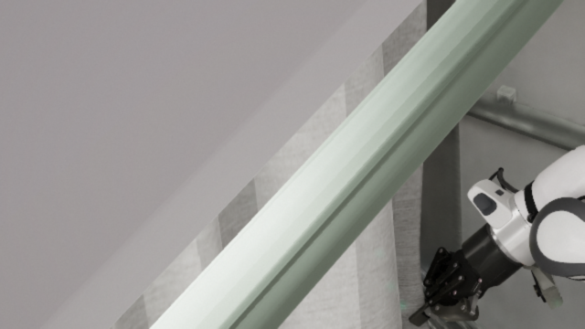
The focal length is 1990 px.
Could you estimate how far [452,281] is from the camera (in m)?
2.677

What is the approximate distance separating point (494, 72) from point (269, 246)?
0.767 feet

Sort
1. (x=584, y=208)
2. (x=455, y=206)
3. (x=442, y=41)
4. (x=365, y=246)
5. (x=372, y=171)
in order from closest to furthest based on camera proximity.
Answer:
(x=372, y=171)
(x=442, y=41)
(x=365, y=246)
(x=584, y=208)
(x=455, y=206)

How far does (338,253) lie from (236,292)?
9.0 centimetres

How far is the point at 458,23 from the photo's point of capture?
1277 millimetres

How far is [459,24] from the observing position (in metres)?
1.276

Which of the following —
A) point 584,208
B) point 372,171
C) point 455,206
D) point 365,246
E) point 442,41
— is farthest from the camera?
point 455,206

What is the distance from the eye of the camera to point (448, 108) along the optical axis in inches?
48.88

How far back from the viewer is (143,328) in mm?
2078

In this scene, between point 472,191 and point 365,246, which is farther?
point 472,191

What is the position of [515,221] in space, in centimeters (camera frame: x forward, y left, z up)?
(261.1, -29.3, -7.5)

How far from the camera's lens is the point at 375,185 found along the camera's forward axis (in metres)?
1.187

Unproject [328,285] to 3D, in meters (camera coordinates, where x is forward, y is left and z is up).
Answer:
(2.357, -0.043, -0.144)

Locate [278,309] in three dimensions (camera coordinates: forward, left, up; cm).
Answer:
(113.0, 0.8, -8.2)

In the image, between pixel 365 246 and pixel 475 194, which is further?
pixel 475 194

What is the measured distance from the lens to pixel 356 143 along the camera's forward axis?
3.922ft

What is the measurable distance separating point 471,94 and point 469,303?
1409mm

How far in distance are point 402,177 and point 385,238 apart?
1.139 m

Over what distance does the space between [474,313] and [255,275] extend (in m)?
1.562

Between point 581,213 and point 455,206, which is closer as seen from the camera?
point 581,213

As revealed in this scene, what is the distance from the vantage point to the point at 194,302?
1.104 meters

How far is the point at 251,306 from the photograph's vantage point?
1.102 metres

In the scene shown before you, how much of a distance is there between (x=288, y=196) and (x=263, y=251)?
4.8 cm
